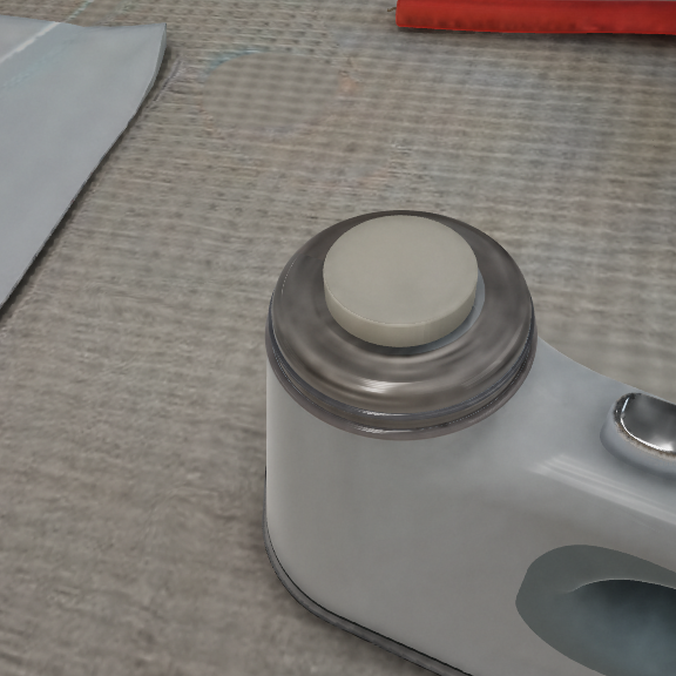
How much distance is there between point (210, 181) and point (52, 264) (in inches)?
3.04

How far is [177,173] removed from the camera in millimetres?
342

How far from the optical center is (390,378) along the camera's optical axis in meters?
0.142

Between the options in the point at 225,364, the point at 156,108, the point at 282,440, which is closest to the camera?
the point at 282,440

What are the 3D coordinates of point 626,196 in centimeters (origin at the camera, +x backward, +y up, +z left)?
(-31.6, 5.6, -11.5)

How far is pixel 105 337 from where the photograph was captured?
284mm

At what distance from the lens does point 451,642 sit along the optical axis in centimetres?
19.4

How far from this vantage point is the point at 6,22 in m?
0.429

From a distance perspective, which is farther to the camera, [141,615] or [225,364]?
[225,364]

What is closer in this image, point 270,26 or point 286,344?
point 286,344

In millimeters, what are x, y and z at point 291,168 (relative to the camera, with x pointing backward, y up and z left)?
(-340, 74, 21)

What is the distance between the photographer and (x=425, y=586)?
182 mm

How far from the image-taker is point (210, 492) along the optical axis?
0.240 metres

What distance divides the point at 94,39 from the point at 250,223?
0.562ft

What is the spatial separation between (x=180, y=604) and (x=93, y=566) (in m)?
0.031

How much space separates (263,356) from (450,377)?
5.58 inches

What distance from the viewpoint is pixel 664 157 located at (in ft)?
1.082

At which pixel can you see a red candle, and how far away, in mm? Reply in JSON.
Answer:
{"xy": [509, 18], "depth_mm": 388}
